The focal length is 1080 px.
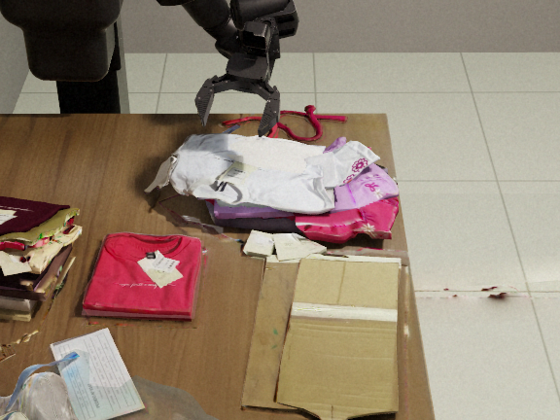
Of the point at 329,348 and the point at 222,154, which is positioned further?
the point at 222,154

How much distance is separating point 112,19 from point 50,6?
13.2 cm

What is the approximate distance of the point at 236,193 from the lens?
2.11m

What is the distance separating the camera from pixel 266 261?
206.2 cm

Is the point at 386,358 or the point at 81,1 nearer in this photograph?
the point at 386,358

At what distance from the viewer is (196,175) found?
7.095ft

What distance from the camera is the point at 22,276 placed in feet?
6.26

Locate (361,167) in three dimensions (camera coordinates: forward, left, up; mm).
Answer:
(2154, -161, 84)

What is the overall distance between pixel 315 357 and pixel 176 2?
2.811 feet

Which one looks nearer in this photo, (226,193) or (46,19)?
(226,193)

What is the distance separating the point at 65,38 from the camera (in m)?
2.33

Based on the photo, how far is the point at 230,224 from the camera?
2153 millimetres

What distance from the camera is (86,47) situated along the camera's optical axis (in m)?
2.34

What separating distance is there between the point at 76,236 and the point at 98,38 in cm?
50.3

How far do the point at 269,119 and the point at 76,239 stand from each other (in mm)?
444

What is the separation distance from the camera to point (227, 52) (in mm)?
2465

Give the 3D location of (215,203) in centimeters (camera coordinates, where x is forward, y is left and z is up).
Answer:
(213.3, 12.7, 1.2)
